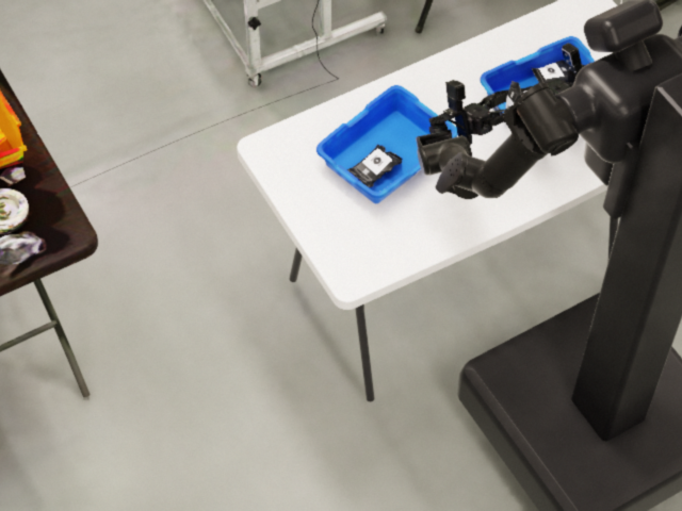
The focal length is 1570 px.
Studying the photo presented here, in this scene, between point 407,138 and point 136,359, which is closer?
point 407,138

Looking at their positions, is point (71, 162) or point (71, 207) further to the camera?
point (71, 162)

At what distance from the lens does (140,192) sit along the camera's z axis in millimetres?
5064

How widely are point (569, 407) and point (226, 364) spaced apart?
1.047 m

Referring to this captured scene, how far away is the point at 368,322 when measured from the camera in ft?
15.756

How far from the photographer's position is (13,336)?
4.764 meters

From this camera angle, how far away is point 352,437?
4.587 metres

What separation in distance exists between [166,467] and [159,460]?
33mm

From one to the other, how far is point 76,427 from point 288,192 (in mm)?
1034

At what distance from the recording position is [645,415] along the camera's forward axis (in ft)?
14.098

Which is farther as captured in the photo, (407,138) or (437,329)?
(437,329)

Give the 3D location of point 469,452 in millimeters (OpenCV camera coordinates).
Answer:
(372, 573, 4561)

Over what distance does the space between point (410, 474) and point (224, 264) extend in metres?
0.913

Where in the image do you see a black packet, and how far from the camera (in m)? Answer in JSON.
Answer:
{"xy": [382, 161], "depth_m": 4.141}

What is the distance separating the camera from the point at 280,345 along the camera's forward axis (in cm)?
475.5

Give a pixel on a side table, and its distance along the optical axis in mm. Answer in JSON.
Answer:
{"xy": [63, 243], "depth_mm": 4043}

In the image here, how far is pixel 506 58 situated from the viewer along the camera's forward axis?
4.392 metres

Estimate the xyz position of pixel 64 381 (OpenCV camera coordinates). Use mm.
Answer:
(-821, 375, 4681)

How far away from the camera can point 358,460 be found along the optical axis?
454.5 cm
